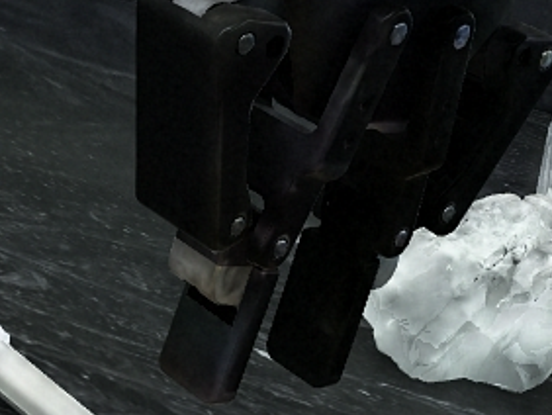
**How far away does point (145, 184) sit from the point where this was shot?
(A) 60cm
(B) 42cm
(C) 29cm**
B

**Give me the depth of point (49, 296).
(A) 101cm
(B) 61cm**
B

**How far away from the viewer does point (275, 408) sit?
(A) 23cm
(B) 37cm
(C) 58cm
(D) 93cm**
C

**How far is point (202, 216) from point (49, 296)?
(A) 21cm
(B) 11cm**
A

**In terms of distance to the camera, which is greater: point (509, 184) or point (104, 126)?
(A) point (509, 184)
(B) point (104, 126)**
A

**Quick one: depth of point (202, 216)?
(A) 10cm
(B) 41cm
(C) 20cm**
B

